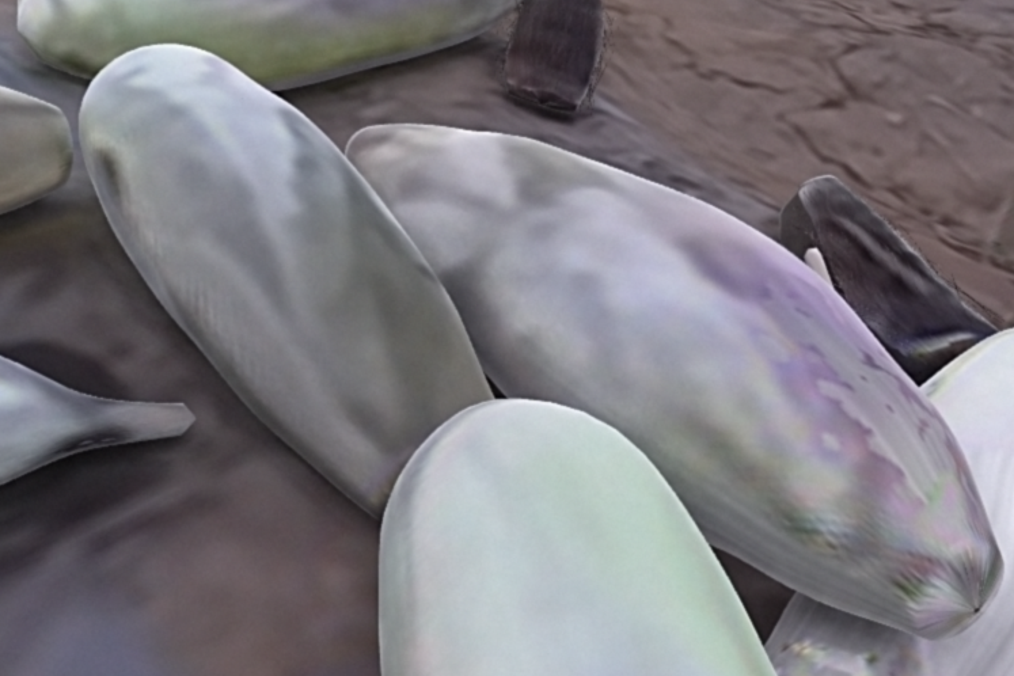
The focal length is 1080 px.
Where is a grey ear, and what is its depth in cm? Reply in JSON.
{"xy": [331, 308], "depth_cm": 22.4}
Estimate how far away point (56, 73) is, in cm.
37.2
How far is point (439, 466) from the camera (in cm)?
17.2
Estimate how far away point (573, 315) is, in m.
0.22
